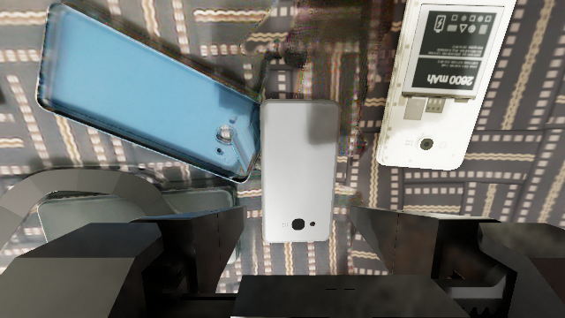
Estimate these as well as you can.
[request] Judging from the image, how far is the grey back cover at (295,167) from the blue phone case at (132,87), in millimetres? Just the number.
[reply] 153
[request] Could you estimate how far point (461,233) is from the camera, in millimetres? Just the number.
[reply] 69
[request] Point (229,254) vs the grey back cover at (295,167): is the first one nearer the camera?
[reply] yep
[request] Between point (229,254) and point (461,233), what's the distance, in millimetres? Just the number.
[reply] 117
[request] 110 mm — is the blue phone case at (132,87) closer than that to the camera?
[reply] nope
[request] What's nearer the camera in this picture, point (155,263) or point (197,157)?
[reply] point (155,263)
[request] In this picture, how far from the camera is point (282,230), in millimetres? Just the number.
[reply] 172
